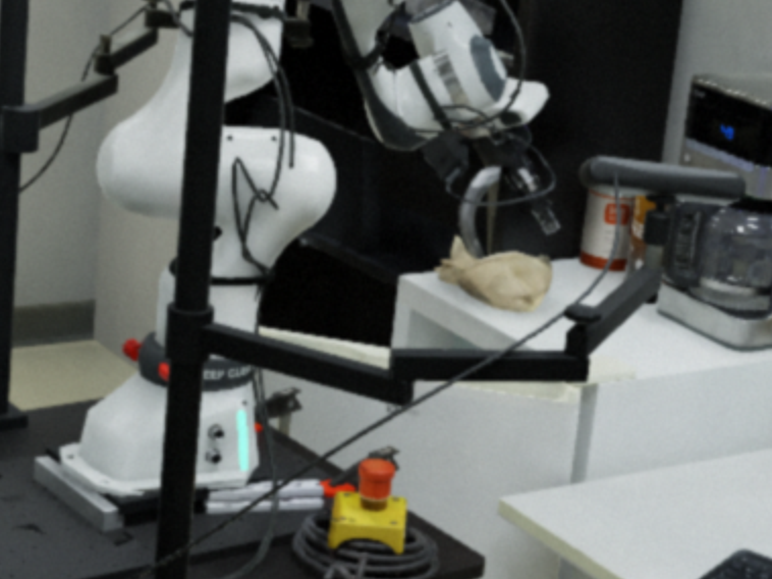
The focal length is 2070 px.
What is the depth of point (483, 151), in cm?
278.5
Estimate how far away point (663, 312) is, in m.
3.06
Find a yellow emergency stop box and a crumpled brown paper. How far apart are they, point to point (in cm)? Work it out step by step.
Yellow emergency stop box: at (388, 510), depth ≈ 223.6 cm
Crumpled brown paper: at (498, 284), depth ≈ 298.8 cm
Difference across the image ≈ 24.1 cm
Depth difference = 298.8 − 223.6 = 75.2 cm
Distance = √(difference across the image² + depth difference²) = √(24.1² + 75.2²) = 79.0 cm
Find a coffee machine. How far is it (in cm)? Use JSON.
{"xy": [764, 125], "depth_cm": 287.4}
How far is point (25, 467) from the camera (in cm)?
235.0
